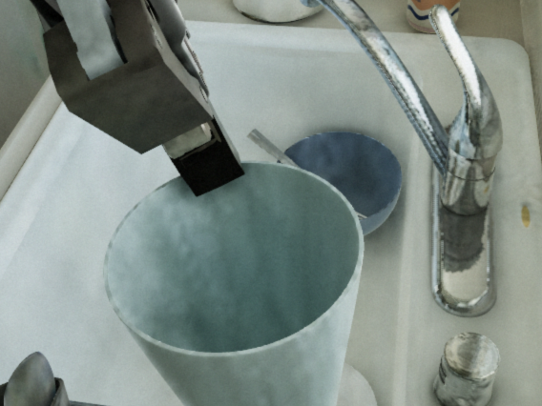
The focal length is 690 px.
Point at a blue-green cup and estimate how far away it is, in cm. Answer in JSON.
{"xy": [218, 292], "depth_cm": 30.0}
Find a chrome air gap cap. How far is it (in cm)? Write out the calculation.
Position in the image: (473, 388)
Edges: (439, 367), (494, 380)
Size in the image = sqrt((494 - 439)**2 + (380 - 367)**2) = 57 px
True size ~ 4.1 cm
Distance from the camera = focal length * true size / size in the image = 690 * 4.1 / 57 = 49.6 cm
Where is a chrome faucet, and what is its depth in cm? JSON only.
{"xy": [351, 21], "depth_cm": 66.3}
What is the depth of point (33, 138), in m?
0.795
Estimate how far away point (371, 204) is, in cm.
94.3
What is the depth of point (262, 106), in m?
0.960
